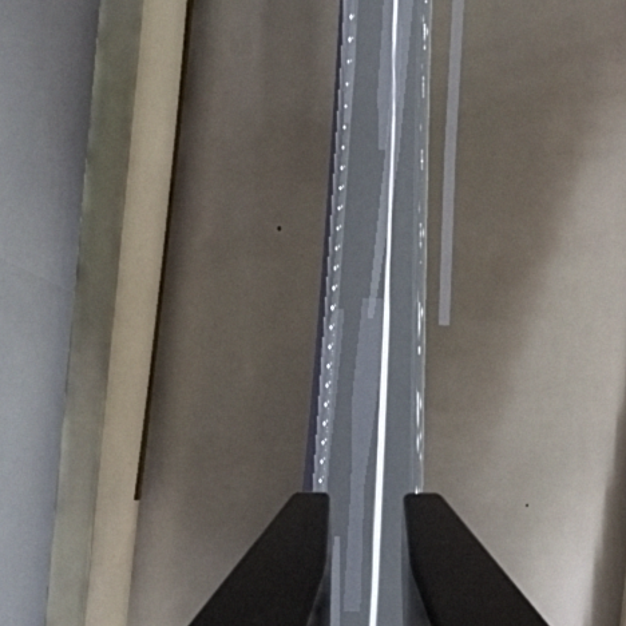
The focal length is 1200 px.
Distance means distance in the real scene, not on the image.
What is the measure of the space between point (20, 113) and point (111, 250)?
0.038 m

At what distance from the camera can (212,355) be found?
0.189 metres

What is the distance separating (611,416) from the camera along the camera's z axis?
0.187 metres

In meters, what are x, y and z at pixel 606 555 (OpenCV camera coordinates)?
(0.046, 0.038, 0.191)

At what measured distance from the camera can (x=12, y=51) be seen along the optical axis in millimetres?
184

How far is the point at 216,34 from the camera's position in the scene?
18.0 centimetres

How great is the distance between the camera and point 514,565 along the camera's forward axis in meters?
0.193

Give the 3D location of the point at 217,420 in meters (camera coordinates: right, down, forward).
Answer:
(-0.015, 0.017, 0.191)

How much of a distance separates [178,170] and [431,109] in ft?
0.131

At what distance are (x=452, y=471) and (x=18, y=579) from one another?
2.88 inches

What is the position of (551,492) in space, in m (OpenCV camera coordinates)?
(0.038, 0.028, 0.190)

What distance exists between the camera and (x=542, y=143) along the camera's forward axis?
179 millimetres

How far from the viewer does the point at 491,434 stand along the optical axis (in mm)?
189

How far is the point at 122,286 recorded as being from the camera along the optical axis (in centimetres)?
16.6

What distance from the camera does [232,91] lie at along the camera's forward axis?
181 mm

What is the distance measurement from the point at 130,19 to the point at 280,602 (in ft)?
0.275

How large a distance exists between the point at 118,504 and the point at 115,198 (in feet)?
0.160
